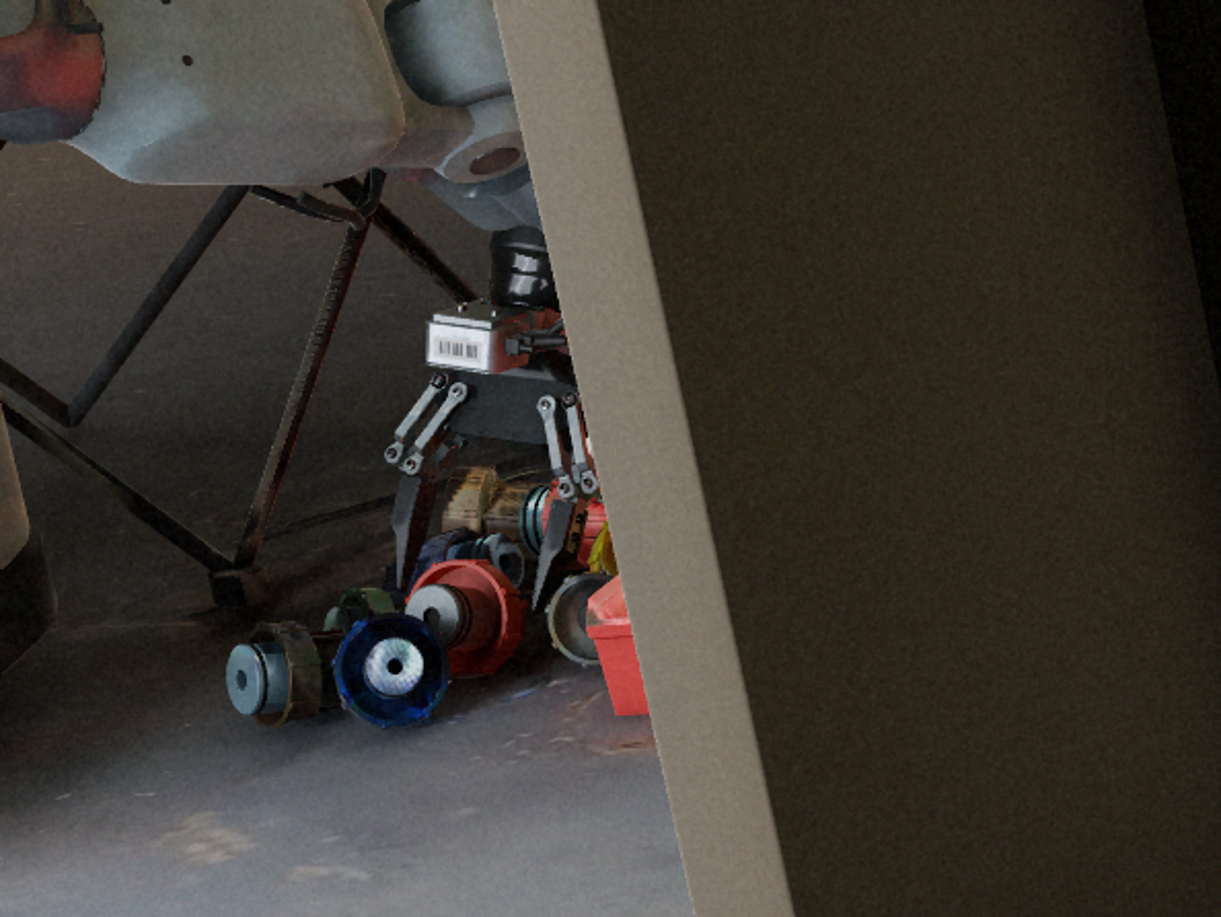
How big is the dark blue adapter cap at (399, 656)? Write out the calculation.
True span ~ 6.0 cm
Edges: (363, 721), (420, 619)
Apparent span = sqrt((420 - 363)**2 + (721 - 619)**2) = 117 px
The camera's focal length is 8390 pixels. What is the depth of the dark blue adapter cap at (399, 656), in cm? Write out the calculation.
Depth = focal length * true span / apparent span = 8390 * 6.0 / 117 = 430.3 cm
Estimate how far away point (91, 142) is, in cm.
396.0
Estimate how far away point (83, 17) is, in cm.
393.0
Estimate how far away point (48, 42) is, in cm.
388.8
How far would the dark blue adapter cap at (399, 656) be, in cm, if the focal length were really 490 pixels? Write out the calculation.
Depth = focal length * true span / apparent span = 490 * 6.0 / 117 = 25.1 cm
